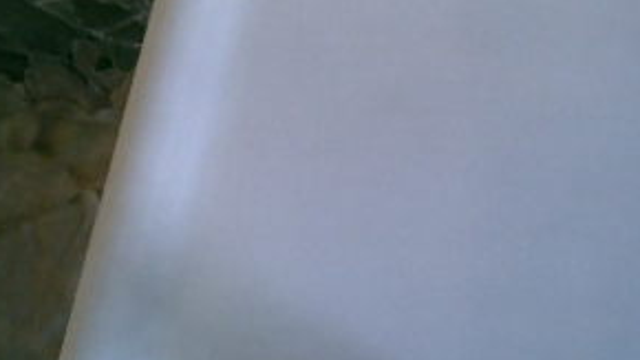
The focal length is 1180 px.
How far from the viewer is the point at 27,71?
891mm

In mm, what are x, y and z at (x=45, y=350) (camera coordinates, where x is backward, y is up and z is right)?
(-824, -118, -192)

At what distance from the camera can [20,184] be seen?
82.5 centimetres

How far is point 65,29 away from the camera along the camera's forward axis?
0.922m

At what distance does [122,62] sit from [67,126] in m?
0.123

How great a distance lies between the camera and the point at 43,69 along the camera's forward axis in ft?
2.929

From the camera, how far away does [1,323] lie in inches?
32.93

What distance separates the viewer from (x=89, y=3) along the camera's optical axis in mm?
825

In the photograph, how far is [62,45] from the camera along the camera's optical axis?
93.1 cm

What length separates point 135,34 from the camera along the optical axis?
871 mm

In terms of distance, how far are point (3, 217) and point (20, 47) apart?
0.478 feet

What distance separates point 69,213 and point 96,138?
0.062 meters

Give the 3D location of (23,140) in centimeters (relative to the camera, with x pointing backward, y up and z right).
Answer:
(-83.9, 2.8, -21.2)

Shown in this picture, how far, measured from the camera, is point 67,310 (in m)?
0.803

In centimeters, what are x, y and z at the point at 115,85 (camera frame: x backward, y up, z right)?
(-90.1, 7.3, -15.7)
